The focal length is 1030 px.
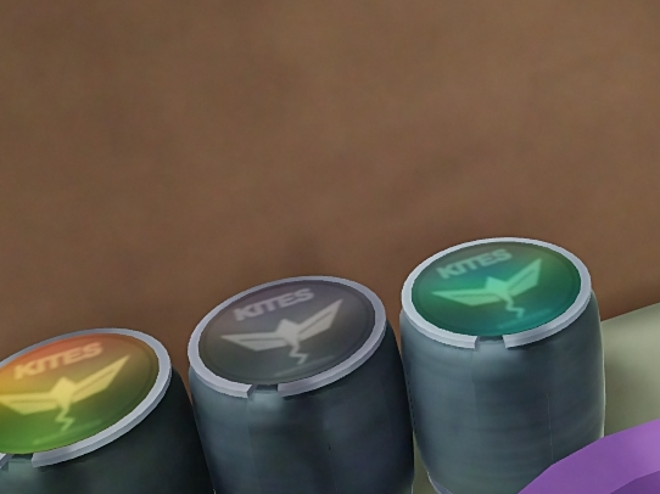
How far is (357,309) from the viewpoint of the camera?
29.4cm

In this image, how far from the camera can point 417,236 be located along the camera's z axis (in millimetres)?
339

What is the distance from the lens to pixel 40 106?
30.0 centimetres

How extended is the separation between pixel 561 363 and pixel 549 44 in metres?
0.105

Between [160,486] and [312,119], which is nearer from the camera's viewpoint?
[160,486]

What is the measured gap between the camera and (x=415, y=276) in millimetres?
304

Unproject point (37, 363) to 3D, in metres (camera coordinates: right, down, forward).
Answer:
(-0.078, 0.031, 0.298)

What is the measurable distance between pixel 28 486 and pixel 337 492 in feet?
0.251

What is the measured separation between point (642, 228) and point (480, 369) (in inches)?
4.71

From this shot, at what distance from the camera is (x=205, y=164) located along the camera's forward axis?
315 mm

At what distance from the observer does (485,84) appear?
0.320 metres

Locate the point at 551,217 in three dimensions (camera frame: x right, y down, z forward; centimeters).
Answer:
(7.6, -1.0, 34.8)

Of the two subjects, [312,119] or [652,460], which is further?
[312,119]

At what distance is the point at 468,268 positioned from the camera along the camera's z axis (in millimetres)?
303

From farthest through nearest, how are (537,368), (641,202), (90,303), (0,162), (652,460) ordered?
(641,202), (90,303), (0,162), (537,368), (652,460)

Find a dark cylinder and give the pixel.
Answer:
[51,464]

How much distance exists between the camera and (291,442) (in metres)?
0.274

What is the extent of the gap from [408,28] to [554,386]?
4.52 inches
